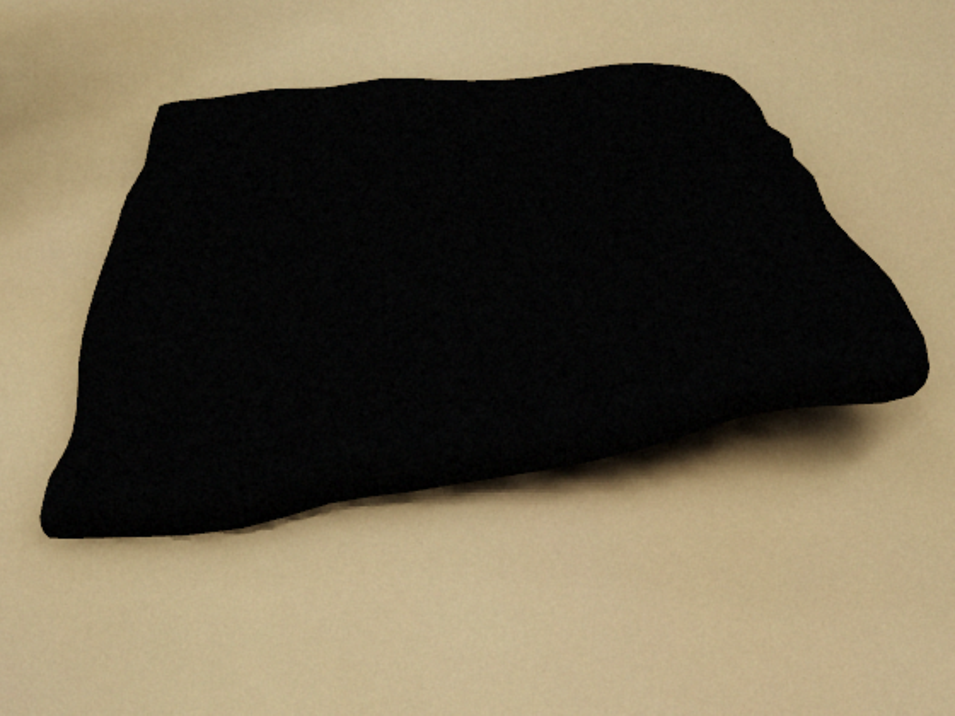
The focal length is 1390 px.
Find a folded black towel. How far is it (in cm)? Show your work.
Position in the image: (596, 263)
Opposite edges: (83, 331), (845, 232)
Apparent size = sqrt((845 - 83)**2 + (331 - 232)**2) = 768 px
Real size ~ 16.3 cm
Depth = focal length * real size / apparent size = 1390 * 16.3 / 768 = 29.5 cm
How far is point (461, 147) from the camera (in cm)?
35.3
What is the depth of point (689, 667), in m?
0.236
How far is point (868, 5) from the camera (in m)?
0.427
